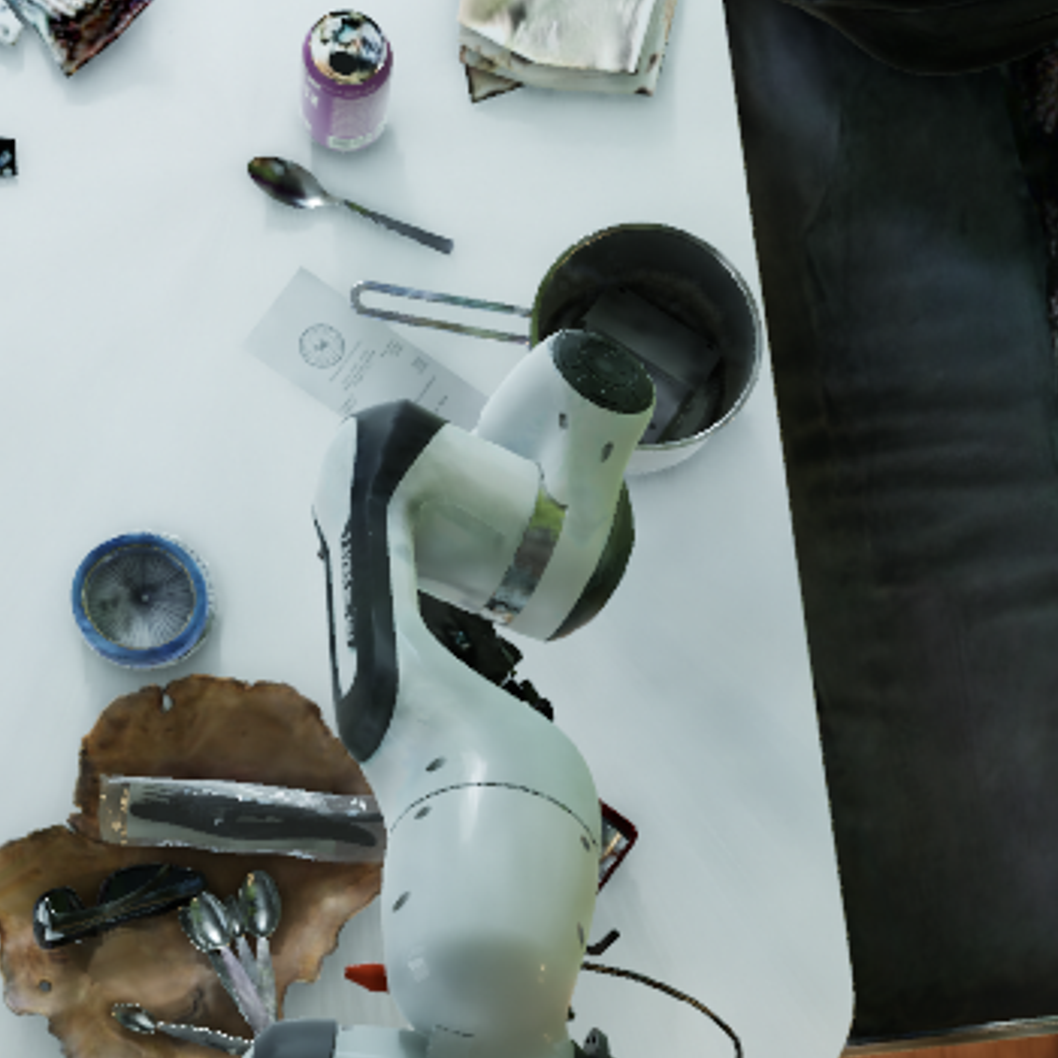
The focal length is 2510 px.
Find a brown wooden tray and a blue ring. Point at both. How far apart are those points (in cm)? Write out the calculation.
Brown wooden tray: pixel (204, 723), depth ~ 180.0 cm
Blue ring: pixel (80, 606), depth ~ 179.6 cm
Difference across the image ~ 12.2 cm
Depth difference = 180.0 - 179.6 = 0.4 cm
Straight-line distance = sqrt(difference across the image**2 + depth difference**2) = sqrt(12.2**2 + 0.4**2) = 12.2 cm
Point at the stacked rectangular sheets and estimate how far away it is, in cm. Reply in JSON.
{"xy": [587, 31], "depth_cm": 194.6}
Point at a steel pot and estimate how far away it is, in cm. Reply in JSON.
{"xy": [675, 285], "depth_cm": 192.6}
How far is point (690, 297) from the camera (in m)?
1.93
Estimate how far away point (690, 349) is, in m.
1.93
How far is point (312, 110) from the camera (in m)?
1.85
